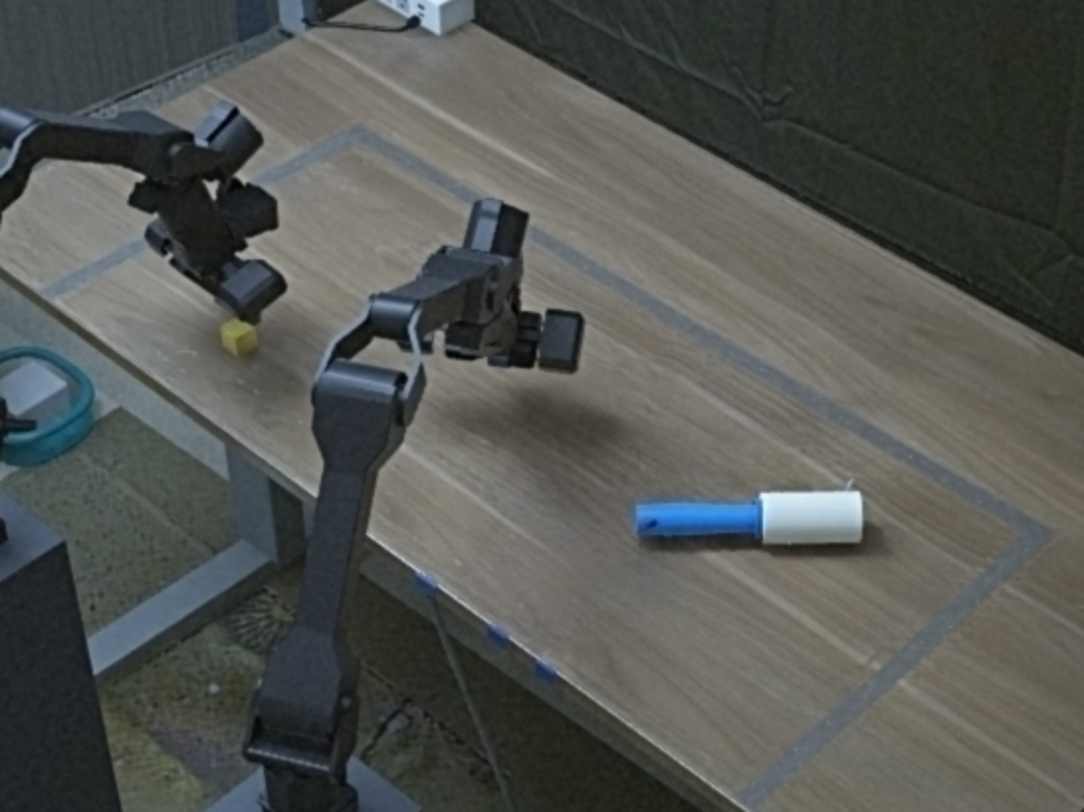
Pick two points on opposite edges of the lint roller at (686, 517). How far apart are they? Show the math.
Physical size ≈ 12.5 cm
Endpoints: (636, 517), (764, 517)
Apparent size = 764 - 636 = 128 px
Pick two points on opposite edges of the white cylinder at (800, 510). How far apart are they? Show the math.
Physical size ≈ 9.5 cm
Endpoints: (765, 511), (861, 509)
Apparent size = √((861 - 765)² + (511 - 509)²) = 96 px
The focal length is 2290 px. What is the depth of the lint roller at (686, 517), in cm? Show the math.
Distance = focal length × physical size / apparent size = 2290 × 12.5 / 128 = 223.6 cm
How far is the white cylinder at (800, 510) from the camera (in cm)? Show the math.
Distance = focal length × physical size / apparent size = 2290 × 9.5 / 96 = 226.6 cm
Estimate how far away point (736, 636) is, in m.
2.177
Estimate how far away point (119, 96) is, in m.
4.144
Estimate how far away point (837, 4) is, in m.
2.531
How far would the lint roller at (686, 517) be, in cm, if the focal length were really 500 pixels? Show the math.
Distance = focal length × physical size / apparent size = 500 × 12.5 / 128 = 48.8 cm
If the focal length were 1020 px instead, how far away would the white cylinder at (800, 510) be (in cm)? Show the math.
Distance = focal length × physical size / apparent size = 1020 × 9.5 / 96 = 100.9 cm
